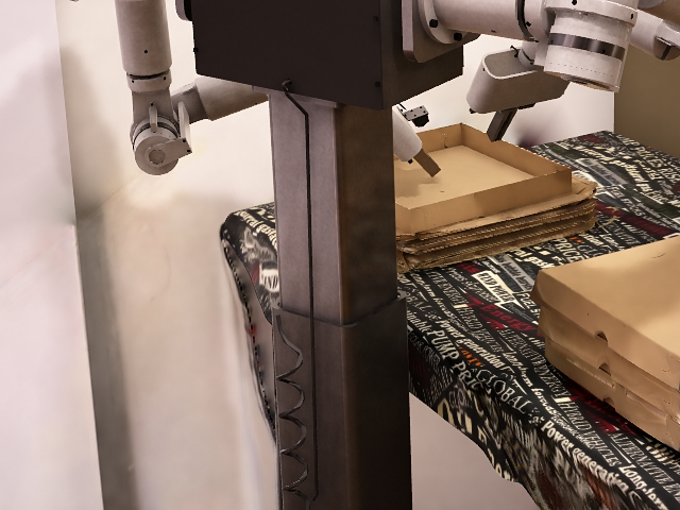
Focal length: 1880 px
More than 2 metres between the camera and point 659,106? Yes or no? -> yes
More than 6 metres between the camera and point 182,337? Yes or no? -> no
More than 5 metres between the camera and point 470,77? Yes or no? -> no
